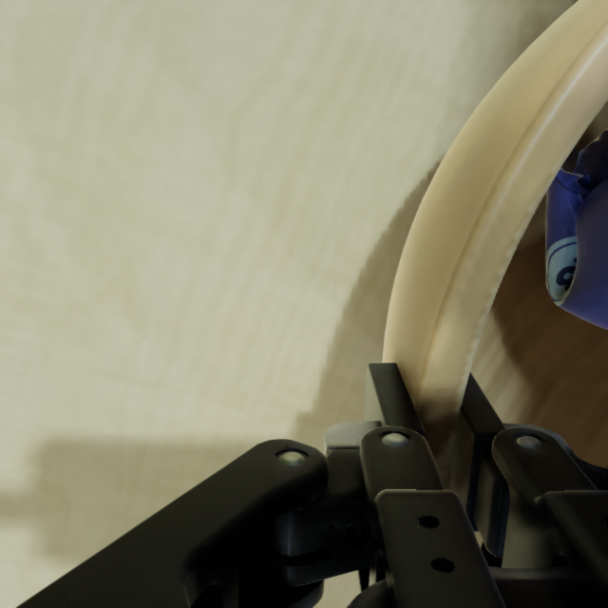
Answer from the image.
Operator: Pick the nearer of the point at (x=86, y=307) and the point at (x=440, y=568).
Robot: point at (x=440, y=568)
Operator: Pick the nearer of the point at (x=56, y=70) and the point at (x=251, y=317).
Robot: point at (x=56, y=70)
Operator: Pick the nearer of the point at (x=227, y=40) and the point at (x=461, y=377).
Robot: point at (x=461, y=377)
